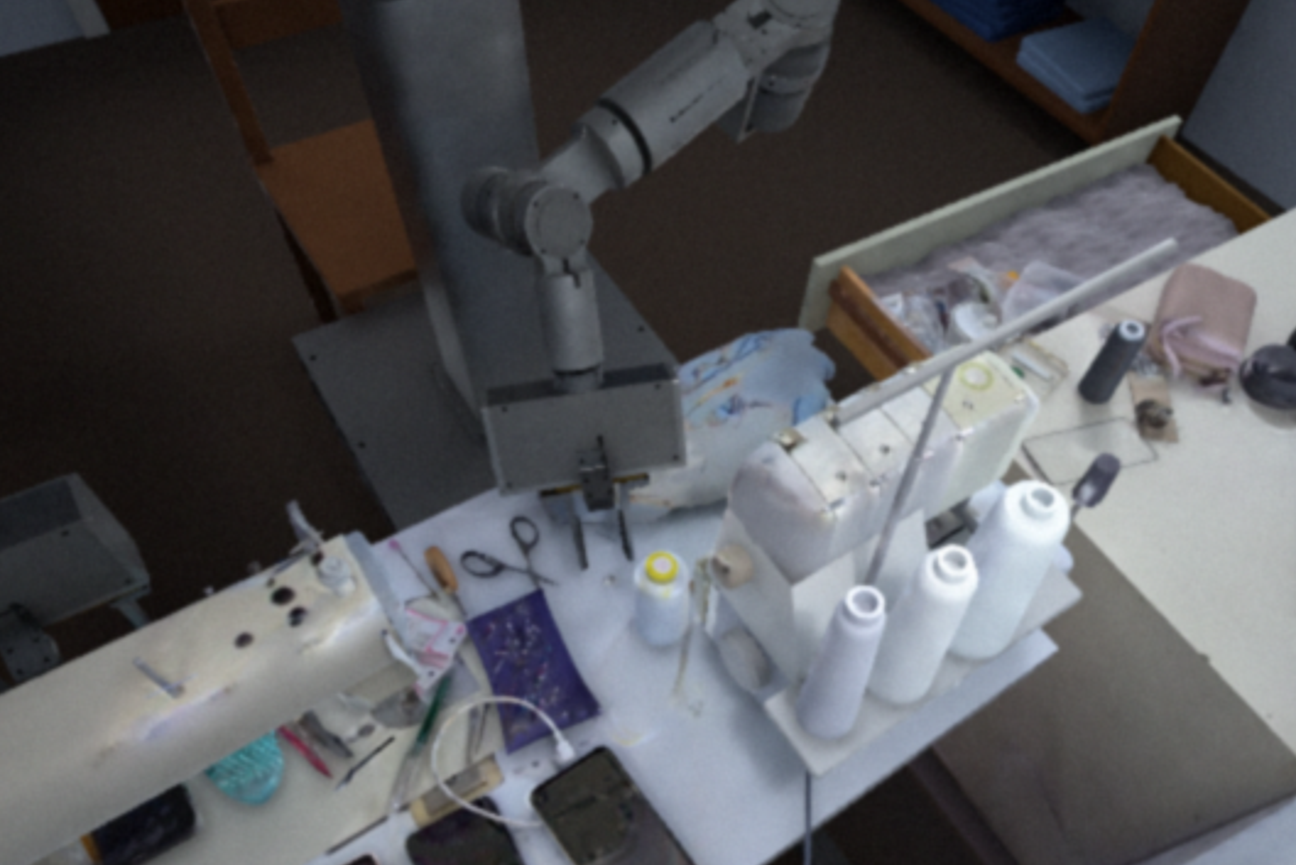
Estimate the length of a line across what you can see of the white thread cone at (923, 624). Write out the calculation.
Actual size ≈ 4.5 cm
Endpoints: (891, 609), (952, 638)
Size in the image = √((952 - 891)² + (638 - 609)²) = 68 px
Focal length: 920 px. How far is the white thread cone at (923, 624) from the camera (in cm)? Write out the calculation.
Depth = focal length · actual size / size in the image = 920 · 4.5 / 68 = 60.9 cm
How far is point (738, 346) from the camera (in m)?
1.03
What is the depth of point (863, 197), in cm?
240.1
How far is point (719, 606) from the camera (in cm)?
80.2
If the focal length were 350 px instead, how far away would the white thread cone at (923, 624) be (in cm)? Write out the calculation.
Depth = focal length · actual size / size in the image = 350 · 4.5 / 68 = 23.2 cm
